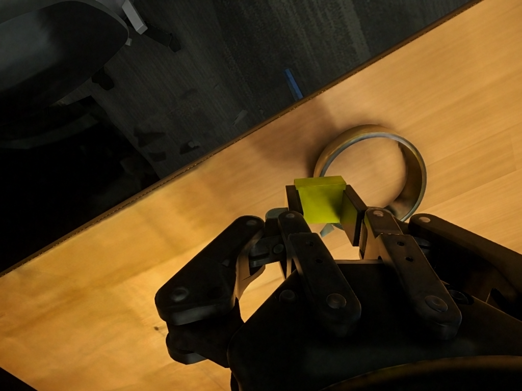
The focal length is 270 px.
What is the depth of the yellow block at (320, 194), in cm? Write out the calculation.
Real span ≈ 2.9 cm
Opposite edges: (319, 177), (322, 222)
Span in the image = sqrt((322 - 319)^2 + (222 - 177)^2) = 45 px
Depth = focal length * real span / span in the image = 270 * 2.9 / 45 = 17.4 cm
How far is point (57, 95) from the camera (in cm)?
51.2
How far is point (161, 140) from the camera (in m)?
1.100
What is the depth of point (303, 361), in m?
0.064
